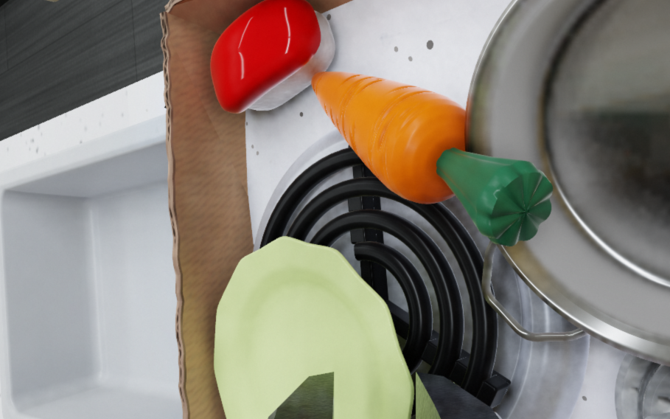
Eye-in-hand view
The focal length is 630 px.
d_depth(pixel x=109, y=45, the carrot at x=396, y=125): 128.4 centimeters
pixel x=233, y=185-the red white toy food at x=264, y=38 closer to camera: The red white toy food at x=264, y=38
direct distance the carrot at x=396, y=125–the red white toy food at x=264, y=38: 8.5 centimeters
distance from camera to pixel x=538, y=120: 17.1 centimeters
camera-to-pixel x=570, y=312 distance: 15.4 centimeters
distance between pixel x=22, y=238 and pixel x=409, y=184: 38.8 centimeters
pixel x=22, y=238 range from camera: 45.8 centimeters
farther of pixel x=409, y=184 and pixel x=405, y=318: Pixel x=405, y=318
